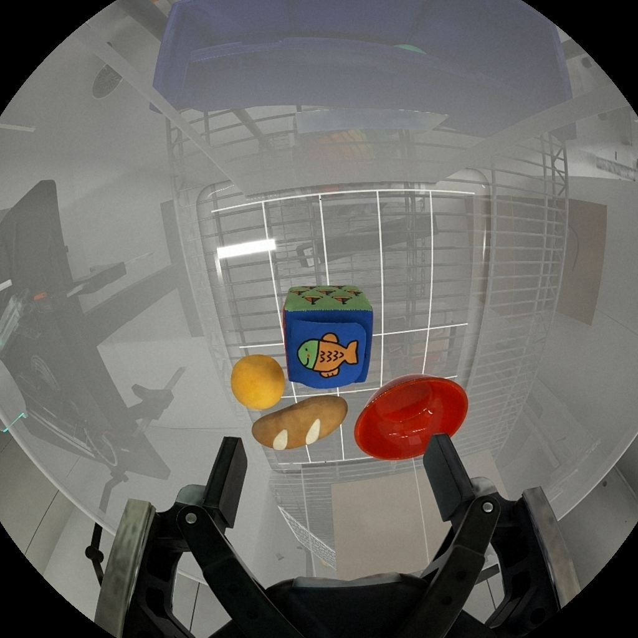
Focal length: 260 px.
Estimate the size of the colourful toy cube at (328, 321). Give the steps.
Physical span ≈ 10.3 cm
Opposite edges: (328, 285), (328, 388)
Apparent span = 388 - 285 = 103 px
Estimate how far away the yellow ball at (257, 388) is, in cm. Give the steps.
Physical span ≈ 6.4 cm
Opposite edges: (257, 354), (257, 409)
Apparent span = 409 - 354 = 55 px
Distance = focal length * physical span / apparent span = 260 * 6.4 / 55 = 30.3 cm
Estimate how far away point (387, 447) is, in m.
0.349
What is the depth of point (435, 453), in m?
0.097
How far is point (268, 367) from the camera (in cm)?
28.3
